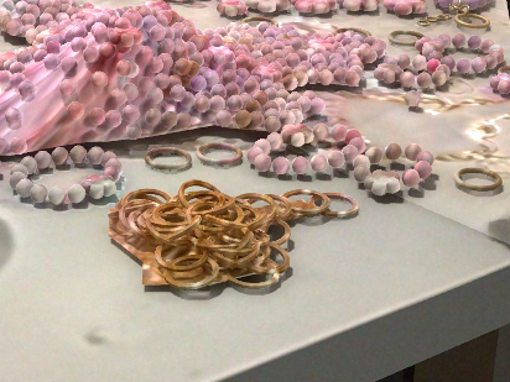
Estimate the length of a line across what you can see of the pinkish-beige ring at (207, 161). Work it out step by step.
True size ≈ 2.3 cm
Opposite edges: (195, 153), (242, 153)
Size in the image = 242 - 195 = 47 px
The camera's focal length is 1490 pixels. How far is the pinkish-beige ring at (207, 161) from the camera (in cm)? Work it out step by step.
Distance = focal length * true size / size in the image = 1490 * 2.3 / 47 = 72.9 cm
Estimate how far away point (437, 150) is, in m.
0.737
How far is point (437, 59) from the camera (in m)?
0.828
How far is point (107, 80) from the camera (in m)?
0.726
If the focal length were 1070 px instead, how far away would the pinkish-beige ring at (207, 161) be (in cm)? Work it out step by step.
Distance = focal length * true size / size in the image = 1070 * 2.3 / 47 = 52.4 cm
